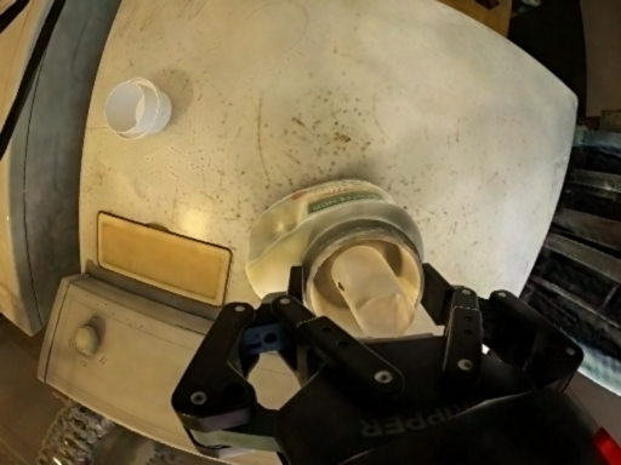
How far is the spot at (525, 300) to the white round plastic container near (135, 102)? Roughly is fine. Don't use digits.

Twenty-eight inches.

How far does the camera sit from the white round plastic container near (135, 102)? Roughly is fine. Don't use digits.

Eleven inches.

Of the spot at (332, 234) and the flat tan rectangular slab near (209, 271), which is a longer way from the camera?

The flat tan rectangular slab near (209, 271).

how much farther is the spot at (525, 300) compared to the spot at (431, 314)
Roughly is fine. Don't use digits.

Eleven inches.

